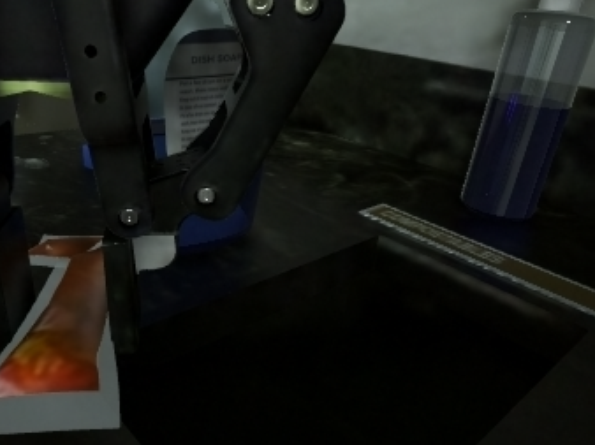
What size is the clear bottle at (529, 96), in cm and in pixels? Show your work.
Actual size ≈ 15.1 cm
Endpoints: (490, 215), (559, 10)
Apparent size = √((559 − 490)² + (215 − 10)²) = 216 px
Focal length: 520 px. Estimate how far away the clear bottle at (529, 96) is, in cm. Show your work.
Distance from the camera = focal length × actual size / apparent size = 520 × 15.1 / 216 = 36.4 cm
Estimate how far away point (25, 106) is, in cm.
100.9
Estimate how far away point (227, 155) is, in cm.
12.0
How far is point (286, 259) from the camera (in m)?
0.327
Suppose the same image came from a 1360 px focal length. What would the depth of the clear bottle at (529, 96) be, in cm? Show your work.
Distance from the camera = focal length × actual size / apparent size = 1360 × 15.1 / 216 = 95.1 cm
